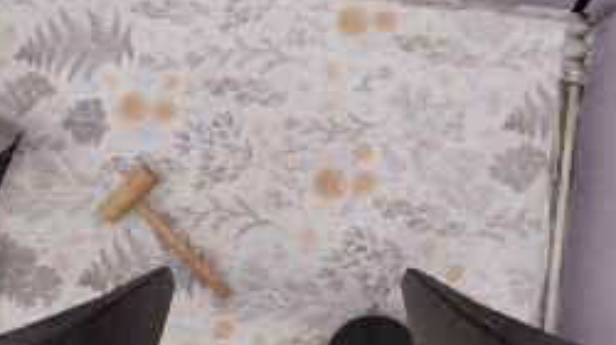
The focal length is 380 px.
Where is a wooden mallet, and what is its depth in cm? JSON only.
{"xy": [129, 195], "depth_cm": 43.1}
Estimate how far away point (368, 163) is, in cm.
44.7
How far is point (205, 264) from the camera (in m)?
0.438
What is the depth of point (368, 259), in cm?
43.6
